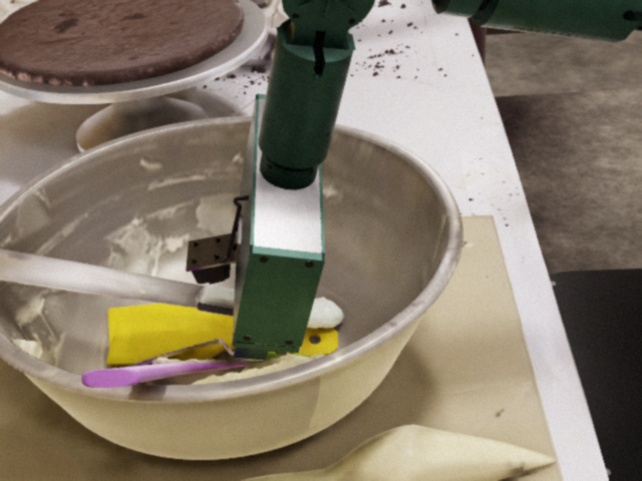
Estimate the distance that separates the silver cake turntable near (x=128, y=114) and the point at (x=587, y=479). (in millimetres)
645 mm.

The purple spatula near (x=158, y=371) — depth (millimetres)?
520 mm.

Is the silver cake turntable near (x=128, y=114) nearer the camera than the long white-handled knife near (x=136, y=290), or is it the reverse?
The long white-handled knife.

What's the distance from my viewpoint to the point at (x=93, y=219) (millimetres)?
813 mm.

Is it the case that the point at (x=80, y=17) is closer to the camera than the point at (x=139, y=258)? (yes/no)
No.

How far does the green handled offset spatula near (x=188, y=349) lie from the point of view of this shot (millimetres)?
748 mm.

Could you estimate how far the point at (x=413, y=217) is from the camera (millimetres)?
759 mm.

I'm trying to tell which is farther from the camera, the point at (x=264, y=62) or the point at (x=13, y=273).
The point at (x=264, y=62).

